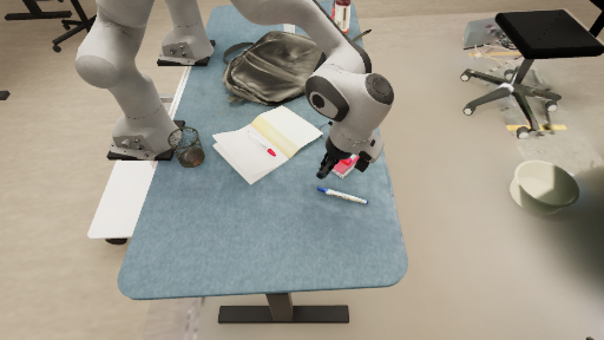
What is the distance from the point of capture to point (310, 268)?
830 millimetres

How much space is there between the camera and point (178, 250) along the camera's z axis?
0.87 meters

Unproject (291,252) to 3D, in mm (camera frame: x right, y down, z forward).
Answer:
(-26, 209, 859)

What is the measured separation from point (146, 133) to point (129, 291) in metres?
0.44

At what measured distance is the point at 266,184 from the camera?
0.99 meters

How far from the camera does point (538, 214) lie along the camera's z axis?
5.737 ft

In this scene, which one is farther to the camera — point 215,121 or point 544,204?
point 544,204

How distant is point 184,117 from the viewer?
1186 millimetres

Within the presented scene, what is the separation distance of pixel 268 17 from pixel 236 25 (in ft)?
3.38

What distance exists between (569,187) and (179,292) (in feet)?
6.37

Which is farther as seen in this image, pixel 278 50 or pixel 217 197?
pixel 278 50

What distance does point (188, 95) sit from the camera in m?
1.26

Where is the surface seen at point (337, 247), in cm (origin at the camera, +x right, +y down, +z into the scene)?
(9.2, 19.8, 86.4)

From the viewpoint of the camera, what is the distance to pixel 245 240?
883 millimetres

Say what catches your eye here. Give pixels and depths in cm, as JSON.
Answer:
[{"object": "white pail", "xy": [562, 189], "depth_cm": 179.6}, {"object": "notebook", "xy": [254, 159], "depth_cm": 102.7}, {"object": "dark backpack", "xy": [276, 65], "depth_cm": 124.7}, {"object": "black mesh pen cup", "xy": [191, 161], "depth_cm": 105.4}]

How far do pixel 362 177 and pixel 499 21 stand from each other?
1671 mm

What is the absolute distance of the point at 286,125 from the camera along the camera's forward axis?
1.13 metres

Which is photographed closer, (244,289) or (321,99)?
(321,99)
